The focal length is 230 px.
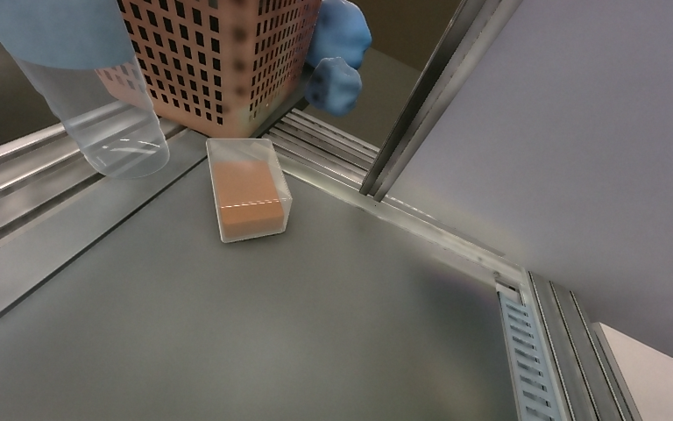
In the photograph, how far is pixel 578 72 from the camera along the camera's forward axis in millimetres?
163

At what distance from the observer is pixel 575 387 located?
212 mm

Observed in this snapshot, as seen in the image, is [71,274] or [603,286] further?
[603,286]

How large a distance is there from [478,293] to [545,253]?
11.5 centimetres

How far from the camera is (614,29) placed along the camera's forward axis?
144 millimetres

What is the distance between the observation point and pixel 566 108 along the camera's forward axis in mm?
178

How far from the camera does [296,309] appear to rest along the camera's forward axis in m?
0.177

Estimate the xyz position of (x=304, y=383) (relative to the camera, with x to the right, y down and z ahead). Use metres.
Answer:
(-0.021, 0.115, 0.151)

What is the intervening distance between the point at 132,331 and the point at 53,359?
3.4 cm

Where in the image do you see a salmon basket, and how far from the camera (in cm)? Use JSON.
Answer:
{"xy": [238, 73], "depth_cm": 19.6}

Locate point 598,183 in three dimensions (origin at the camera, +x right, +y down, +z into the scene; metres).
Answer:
(0.238, -0.024, 0.206)

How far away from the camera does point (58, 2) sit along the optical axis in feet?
0.367

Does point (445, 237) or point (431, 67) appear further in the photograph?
point (445, 237)

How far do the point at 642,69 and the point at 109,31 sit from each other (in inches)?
13.29

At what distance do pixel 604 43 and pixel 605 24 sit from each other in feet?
0.037

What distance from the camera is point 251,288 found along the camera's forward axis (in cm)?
17.7

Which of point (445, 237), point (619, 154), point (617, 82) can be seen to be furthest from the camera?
point (445, 237)

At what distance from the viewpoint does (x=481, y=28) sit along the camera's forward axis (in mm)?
153
